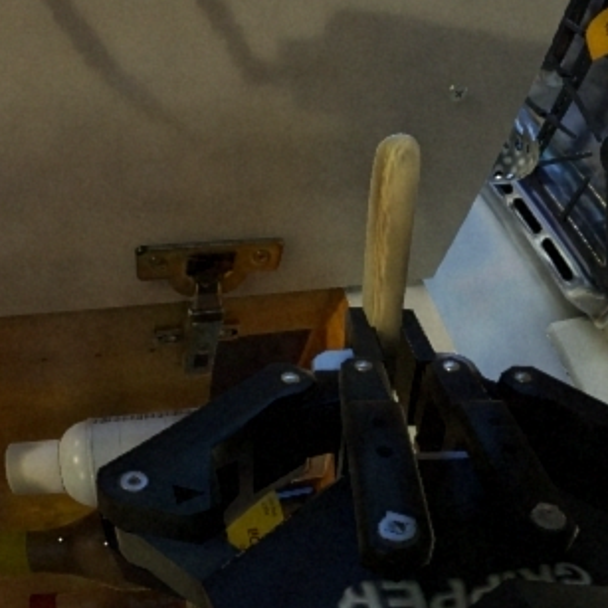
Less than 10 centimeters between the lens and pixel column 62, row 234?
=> No.
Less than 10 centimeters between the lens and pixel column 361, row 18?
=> No.
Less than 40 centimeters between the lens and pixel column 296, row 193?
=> Yes.
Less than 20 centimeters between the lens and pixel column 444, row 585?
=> Yes.
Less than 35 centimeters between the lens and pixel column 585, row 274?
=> No.
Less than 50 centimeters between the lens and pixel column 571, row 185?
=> No.
